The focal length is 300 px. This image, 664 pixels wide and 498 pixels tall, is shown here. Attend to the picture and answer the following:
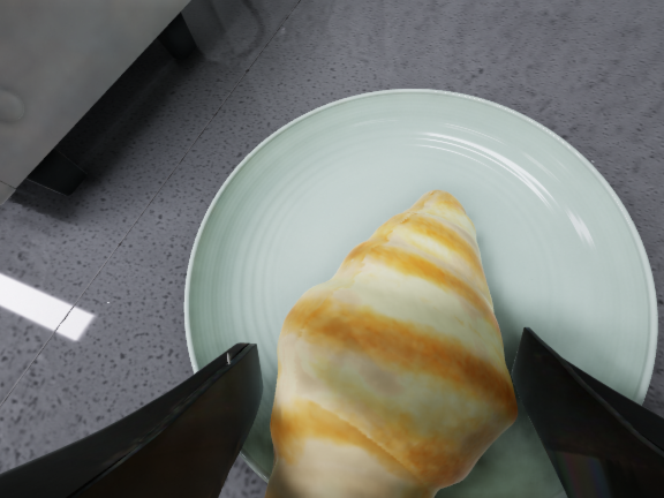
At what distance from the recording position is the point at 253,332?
0.146m

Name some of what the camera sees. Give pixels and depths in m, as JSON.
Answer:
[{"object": "striped croissant bread", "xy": [416, 415], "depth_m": 0.072}]

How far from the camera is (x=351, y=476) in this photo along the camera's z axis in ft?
0.246

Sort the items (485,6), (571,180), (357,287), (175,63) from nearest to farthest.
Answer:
(357,287) → (571,180) → (485,6) → (175,63)

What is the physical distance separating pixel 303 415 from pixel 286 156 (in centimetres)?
13.3

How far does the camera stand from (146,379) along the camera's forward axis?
15.7 centimetres

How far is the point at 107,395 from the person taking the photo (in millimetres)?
158

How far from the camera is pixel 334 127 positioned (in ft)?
0.566

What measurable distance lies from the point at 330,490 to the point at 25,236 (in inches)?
9.39

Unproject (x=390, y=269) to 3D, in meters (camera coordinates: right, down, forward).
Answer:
(0.020, 0.007, 0.096)

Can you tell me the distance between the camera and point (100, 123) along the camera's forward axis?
240mm

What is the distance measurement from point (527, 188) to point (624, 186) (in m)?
0.056

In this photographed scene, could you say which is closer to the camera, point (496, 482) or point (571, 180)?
point (496, 482)

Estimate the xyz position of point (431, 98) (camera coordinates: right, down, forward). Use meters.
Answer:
(0.057, -0.084, 0.159)

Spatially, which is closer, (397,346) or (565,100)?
(397,346)

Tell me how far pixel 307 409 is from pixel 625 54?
286 millimetres

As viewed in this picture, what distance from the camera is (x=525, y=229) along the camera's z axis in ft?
0.463

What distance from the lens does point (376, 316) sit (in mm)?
83
